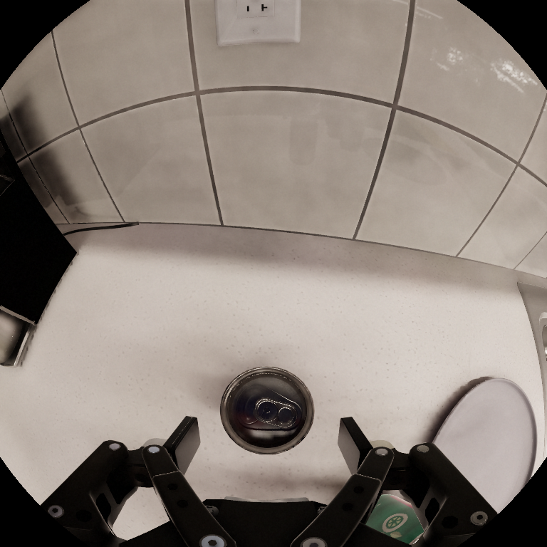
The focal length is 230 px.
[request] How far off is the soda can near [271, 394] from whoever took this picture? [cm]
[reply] Somewhere near 11.9 cm.
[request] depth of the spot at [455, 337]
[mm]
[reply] 232 mm, roughly.
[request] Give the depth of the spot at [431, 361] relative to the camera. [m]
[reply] It's about 0.217 m away.
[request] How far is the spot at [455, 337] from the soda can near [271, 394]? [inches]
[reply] The distance is about 10.8 in.
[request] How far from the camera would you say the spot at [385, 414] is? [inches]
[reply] About 7.4 in.
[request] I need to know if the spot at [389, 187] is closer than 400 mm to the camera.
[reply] yes
